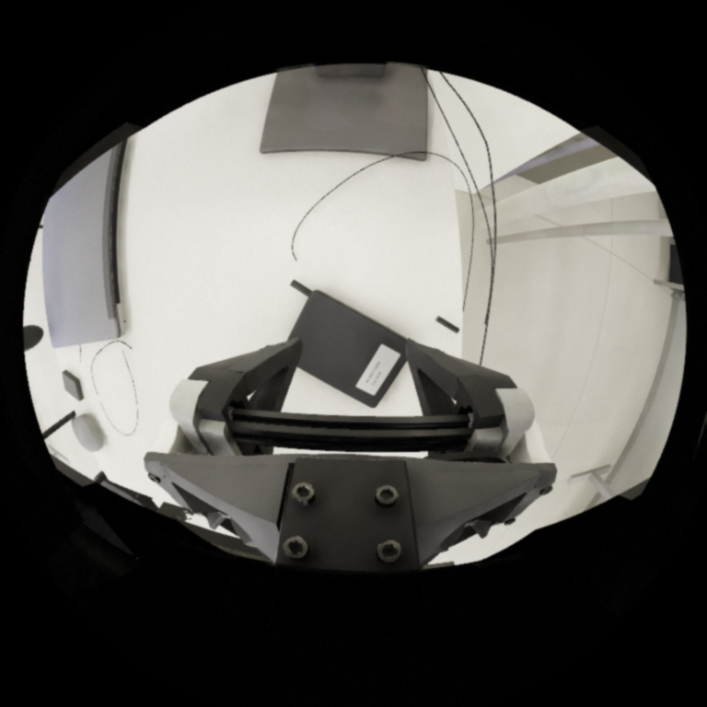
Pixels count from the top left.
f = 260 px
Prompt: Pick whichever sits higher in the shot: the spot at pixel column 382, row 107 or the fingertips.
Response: In the shot, the spot at pixel column 382, row 107 appears higher than the fingertips.

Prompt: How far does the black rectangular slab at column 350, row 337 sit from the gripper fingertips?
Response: 47 millimeters from the fingertips.

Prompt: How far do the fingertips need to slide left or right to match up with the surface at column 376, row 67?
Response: About 16 millimeters to the right.

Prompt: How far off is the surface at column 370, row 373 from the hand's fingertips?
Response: It's 62 millimeters.

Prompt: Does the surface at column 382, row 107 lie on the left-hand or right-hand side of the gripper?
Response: Confirmed: right.

